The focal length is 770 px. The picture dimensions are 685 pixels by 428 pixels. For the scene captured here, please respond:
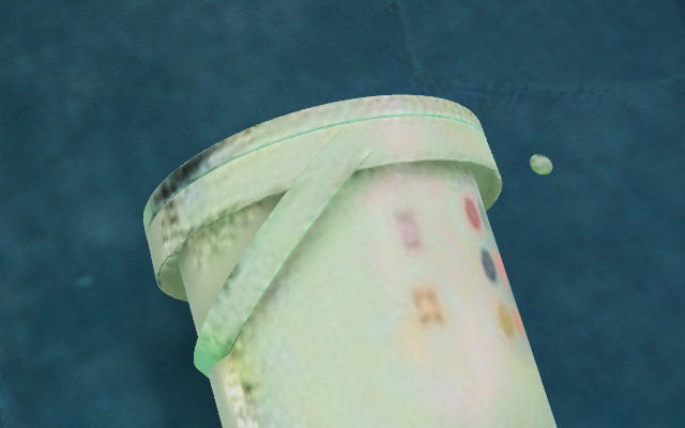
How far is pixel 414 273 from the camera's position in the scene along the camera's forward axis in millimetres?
257

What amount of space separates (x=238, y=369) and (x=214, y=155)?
0.244ft

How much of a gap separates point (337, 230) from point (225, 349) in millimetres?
58

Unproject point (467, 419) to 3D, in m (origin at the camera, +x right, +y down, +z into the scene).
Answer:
(0.039, 0.065, 0.243)

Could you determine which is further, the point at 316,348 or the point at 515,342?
the point at 515,342

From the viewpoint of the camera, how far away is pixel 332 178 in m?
0.251

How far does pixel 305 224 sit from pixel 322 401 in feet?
0.187

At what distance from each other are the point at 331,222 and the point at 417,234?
0.030m

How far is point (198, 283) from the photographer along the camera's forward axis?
0.284 metres

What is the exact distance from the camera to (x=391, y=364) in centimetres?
24.5

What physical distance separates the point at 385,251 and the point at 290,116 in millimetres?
56

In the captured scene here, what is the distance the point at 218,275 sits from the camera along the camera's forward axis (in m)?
0.273

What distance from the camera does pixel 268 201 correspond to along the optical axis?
26.5 cm

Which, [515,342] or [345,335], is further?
[515,342]

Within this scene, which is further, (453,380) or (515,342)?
(515,342)

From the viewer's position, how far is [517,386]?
0.260 meters

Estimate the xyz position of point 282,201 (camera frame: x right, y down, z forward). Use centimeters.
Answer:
(-2.0, -0.4, 25.0)

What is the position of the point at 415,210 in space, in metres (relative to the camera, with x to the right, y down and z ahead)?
(0.025, -0.001, 0.266)

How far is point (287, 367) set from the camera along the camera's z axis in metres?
0.252

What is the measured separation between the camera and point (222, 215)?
0.260 meters
